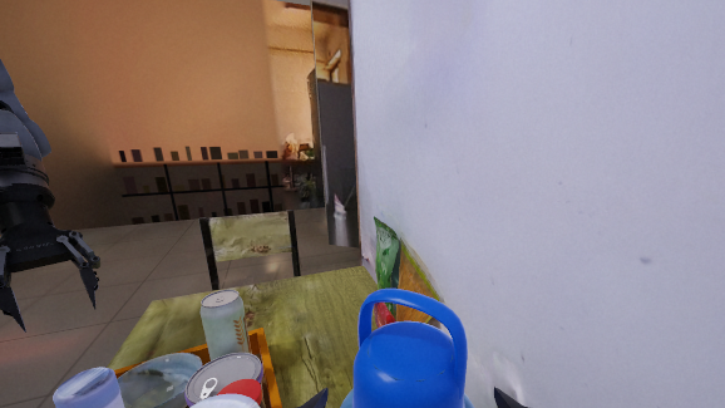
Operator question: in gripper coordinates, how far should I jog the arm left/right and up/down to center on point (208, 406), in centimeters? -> Left 21.1 centimeters, down 9.4 centimeters.
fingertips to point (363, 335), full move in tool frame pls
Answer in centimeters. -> Left 3.1 centimeters, up 2.7 centimeters, forward 0.6 centimeters.
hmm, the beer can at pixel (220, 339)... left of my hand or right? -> Left.
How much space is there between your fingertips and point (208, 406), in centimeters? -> 26.1 centimeters.
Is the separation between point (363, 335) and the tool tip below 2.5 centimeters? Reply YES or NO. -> NO.
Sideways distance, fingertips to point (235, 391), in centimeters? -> Left 22.1 centimeters.
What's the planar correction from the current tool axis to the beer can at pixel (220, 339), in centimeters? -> Left 30.6 centimeters, down 9.4 centimeters.
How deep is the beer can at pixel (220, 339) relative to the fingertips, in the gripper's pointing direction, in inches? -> 11.8 inches.
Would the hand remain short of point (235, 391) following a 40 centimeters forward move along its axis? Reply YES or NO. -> NO.
